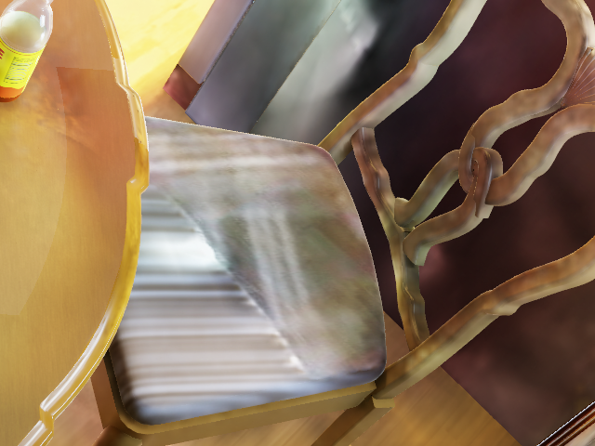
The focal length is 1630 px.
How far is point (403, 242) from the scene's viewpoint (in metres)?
2.286

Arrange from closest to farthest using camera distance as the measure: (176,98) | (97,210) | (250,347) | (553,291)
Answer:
1. (97,210)
2. (553,291)
3. (250,347)
4. (176,98)

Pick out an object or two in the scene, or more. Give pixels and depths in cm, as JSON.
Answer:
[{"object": "wooden chair", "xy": [267, 316], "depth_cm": 218.9}, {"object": "bottle", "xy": [15, 59], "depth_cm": 175.5}]

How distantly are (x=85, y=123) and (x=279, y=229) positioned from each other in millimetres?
484

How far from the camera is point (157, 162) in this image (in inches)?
88.45

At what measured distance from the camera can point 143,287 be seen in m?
2.132

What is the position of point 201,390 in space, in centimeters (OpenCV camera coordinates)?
(-12.4, 21.6, 209.0)

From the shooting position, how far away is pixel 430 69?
226.0cm

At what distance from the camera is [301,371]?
216.9 centimetres

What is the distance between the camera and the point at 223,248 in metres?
2.218

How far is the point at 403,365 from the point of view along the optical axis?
2215 mm

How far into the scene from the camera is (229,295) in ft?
7.159

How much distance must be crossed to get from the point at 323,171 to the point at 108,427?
1.683 feet

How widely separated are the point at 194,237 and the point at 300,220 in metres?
0.171

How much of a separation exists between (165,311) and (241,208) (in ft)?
0.711

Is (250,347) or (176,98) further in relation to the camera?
(176,98)

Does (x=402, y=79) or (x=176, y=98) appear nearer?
(x=402, y=79)

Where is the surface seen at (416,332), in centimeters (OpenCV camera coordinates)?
(16.3, 14.9, 222.3)
